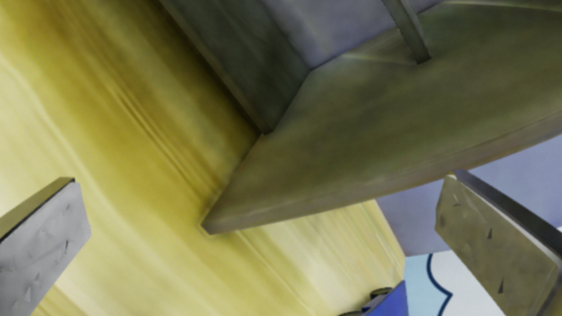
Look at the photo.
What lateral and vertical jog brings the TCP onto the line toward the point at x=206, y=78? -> 44 mm to the left / 10 mm up.
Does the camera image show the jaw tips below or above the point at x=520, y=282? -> Above.
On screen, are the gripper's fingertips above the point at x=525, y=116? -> No.
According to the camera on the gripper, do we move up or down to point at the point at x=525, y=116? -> Up.
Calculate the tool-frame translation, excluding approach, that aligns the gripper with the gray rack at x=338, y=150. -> 49 mm to the right / 22 mm down.
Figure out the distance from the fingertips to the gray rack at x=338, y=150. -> 127 mm.
